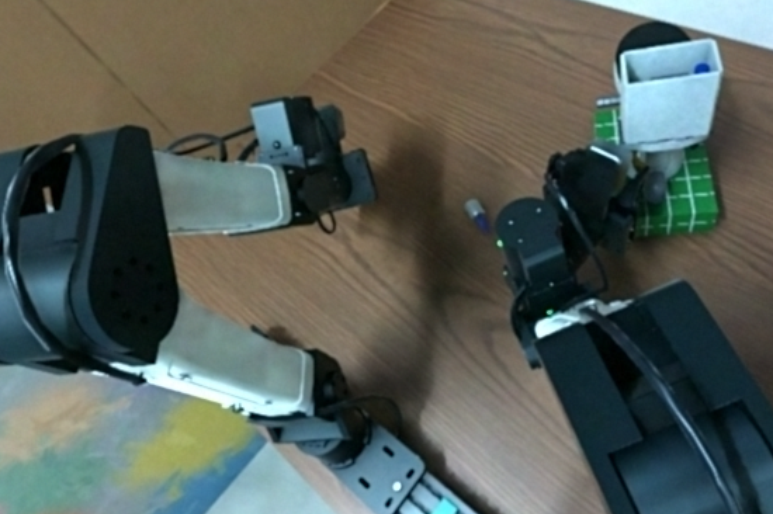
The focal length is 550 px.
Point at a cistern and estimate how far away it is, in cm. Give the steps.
Position in the image: (682, 84)
Edges: (664, 46), (674, 137)
Size in pixels = sqrt((674 - 664)^2 + (137 - 46)^2) = 92 px
Real size ≈ 8.6 cm
Depth = focal length * real size / size in pixels = 550 * 8.6 / 92 = 51.4 cm
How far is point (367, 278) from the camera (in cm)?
77.1
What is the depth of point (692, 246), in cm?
67.4
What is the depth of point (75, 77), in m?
0.756
